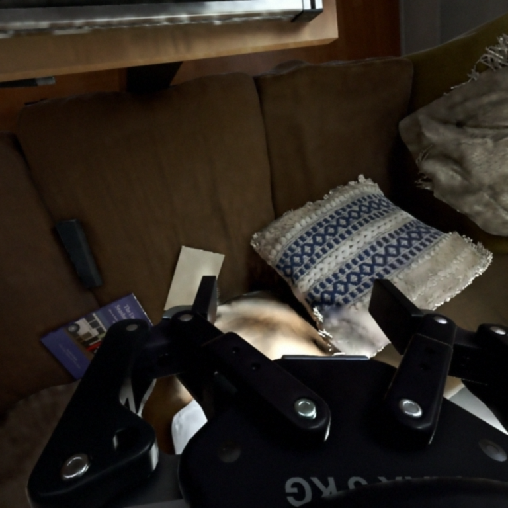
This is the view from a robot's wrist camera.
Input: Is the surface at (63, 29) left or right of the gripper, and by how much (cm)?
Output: left by 25.0 cm
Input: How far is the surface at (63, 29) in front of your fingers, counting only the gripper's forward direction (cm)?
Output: 28.7 cm
